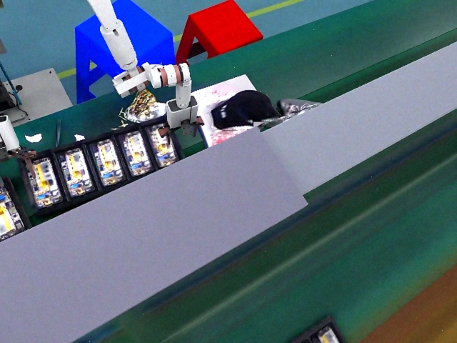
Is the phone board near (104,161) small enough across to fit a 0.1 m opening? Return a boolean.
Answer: True
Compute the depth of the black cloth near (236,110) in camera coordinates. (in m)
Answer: ~1.40 m
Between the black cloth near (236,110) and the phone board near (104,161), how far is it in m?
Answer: ~0.51 m
